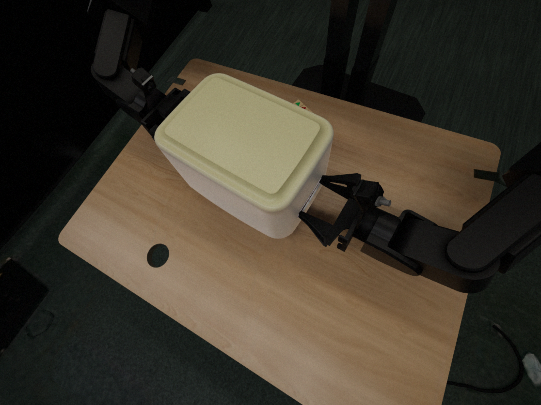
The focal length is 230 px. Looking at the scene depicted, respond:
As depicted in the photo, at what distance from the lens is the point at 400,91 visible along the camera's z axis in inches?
51.99

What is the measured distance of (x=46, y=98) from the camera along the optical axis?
3.727 feet

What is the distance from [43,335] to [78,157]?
940 mm

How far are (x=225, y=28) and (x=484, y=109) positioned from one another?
173.1 centimetres

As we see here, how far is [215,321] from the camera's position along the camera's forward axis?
0.442 meters

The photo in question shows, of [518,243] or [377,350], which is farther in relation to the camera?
[377,350]

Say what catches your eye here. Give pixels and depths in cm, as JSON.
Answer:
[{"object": "white plastic bin", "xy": [248, 146], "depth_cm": 32.5}]

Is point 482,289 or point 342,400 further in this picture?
point 342,400

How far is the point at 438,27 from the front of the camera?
1432 millimetres

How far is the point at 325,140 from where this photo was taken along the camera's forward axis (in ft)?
1.075

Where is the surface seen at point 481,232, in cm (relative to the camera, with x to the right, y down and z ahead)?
(24.5, 3.5, 27.1)

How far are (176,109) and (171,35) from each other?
169.3cm

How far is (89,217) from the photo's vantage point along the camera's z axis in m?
0.546

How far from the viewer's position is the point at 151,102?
1.414 ft

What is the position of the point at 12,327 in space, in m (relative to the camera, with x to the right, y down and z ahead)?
(-1.267, 0.609, 1.165)

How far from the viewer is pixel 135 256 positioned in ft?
1.647

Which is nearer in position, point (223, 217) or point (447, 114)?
point (223, 217)

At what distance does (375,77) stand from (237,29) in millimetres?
1052
